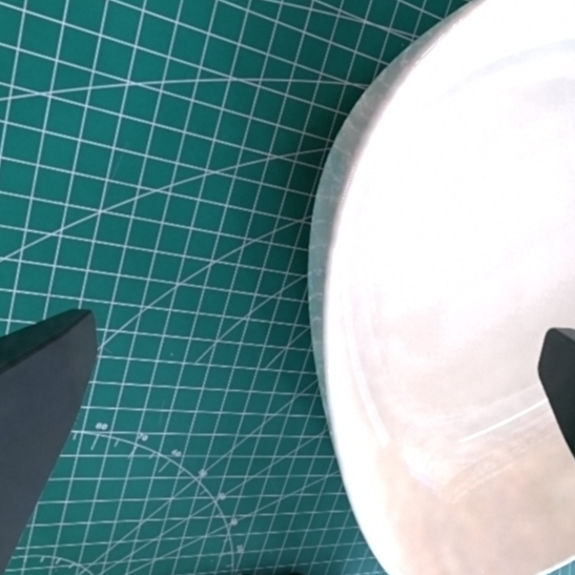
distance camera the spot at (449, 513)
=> 249mm
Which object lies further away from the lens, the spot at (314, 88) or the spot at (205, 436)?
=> the spot at (205, 436)
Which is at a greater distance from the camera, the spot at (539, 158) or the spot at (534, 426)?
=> the spot at (534, 426)
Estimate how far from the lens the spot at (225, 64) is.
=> 172mm
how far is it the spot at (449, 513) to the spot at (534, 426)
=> 67mm
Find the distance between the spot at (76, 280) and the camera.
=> 179mm
